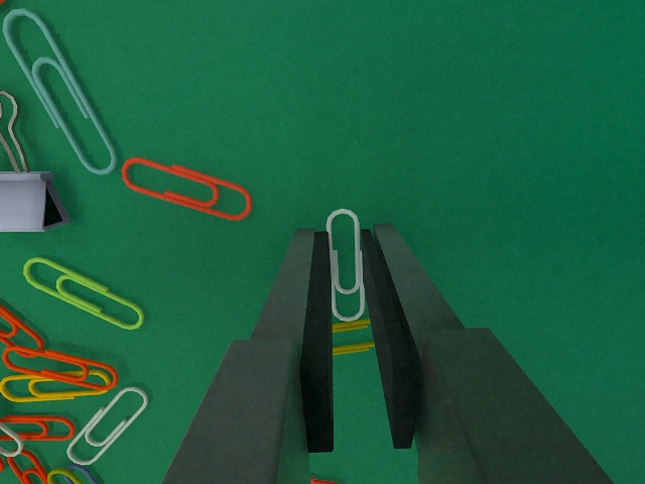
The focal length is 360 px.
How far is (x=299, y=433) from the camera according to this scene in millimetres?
36

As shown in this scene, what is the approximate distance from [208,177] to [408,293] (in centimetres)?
4.8

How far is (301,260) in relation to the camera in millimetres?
65

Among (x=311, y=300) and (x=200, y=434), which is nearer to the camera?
(x=200, y=434)

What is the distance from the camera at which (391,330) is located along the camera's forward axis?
4.5 centimetres

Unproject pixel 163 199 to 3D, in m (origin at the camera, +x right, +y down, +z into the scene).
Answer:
(-0.033, -0.009, 0.077)

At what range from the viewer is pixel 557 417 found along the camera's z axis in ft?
0.085

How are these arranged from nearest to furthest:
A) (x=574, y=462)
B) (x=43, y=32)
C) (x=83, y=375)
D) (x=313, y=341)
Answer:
1. (x=574, y=462)
2. (x=313, y=341)
3. (x=43, y=32)
4. (x=83, y=375)

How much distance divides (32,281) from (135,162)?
39 mm

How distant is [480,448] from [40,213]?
0.276 ft

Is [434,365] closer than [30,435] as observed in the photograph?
Yes

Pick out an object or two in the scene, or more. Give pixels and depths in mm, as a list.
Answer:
- orange-red paper clip (33, 420): 96 mm
- lavender binder clip (36, 197): 73 mm
- pale blue paper clip (39, 88): 70 mm
- lime paper clip (76, 275): 83 mm
- red paper clip (204, 180): 76 mm
- white paper clip (329, 228): 79 mm

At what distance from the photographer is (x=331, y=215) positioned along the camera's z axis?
0.256ft

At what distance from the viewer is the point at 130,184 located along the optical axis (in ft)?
0.249

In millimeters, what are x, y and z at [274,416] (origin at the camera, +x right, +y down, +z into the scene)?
(-4, 13, 28)

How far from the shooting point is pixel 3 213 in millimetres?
72

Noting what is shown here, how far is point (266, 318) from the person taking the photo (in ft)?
0.157
